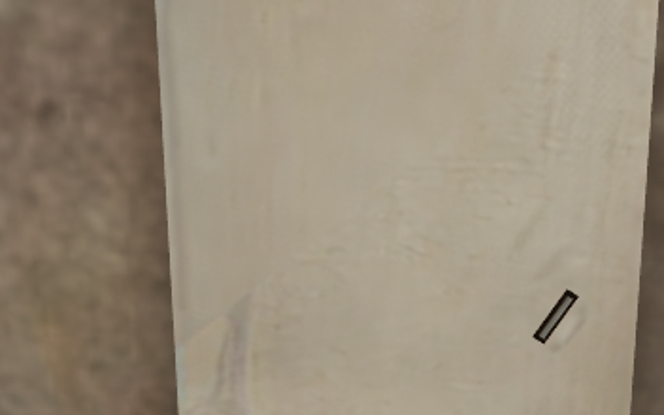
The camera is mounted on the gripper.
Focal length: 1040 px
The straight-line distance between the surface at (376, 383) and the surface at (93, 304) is 6.7cm.
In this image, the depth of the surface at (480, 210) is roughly 16.4cm.
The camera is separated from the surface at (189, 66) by 16.1cm.
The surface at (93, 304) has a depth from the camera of 21.1cm.
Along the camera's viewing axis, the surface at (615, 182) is 16.2cm out.
